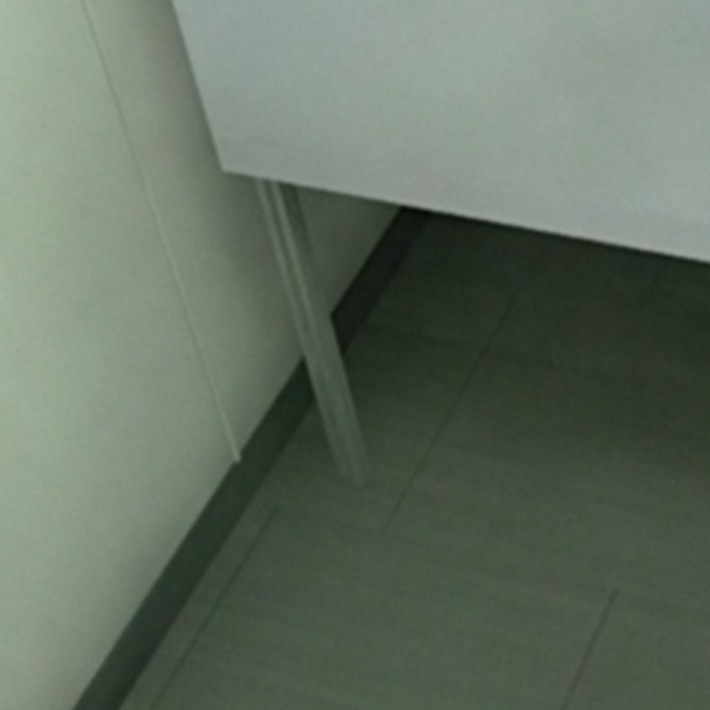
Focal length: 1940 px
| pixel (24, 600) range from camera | 9.1 ft |
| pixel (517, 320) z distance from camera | 11.4 ft |
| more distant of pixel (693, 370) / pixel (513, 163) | pixel (693, 370) |
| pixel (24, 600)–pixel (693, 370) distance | 4.0 ft |
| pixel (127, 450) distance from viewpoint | 9.6 ft |
